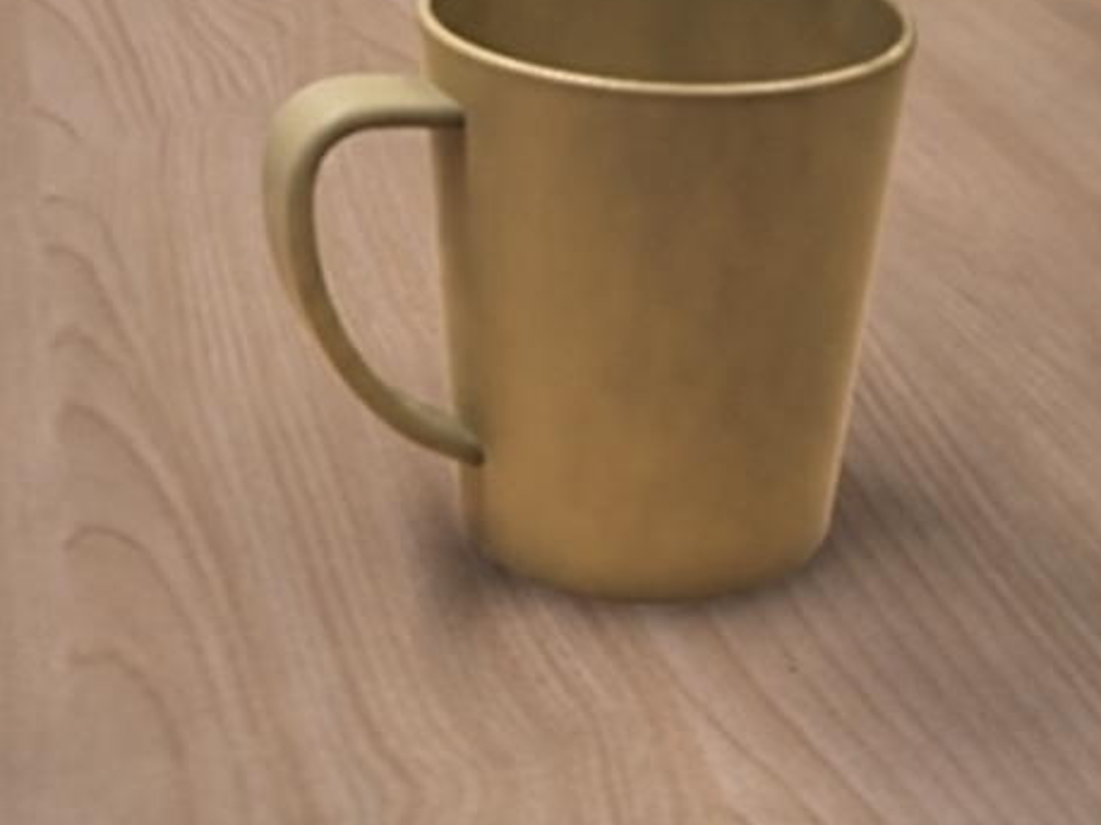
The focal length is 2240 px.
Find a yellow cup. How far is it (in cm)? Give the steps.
Position in the image: (682, 449)
Edge pixels: (261, 200), (865, 309)
Apparent size = √((865 - 261)² + (309 - 200)²) = 614 px
Real size ≈ 10.5 cm
Depth = focal length · real size / apparent size = 2240 · 10.5 / 614 = 38.3 cm
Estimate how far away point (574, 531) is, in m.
0.393
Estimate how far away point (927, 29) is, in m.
0.731
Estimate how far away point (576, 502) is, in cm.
39.0
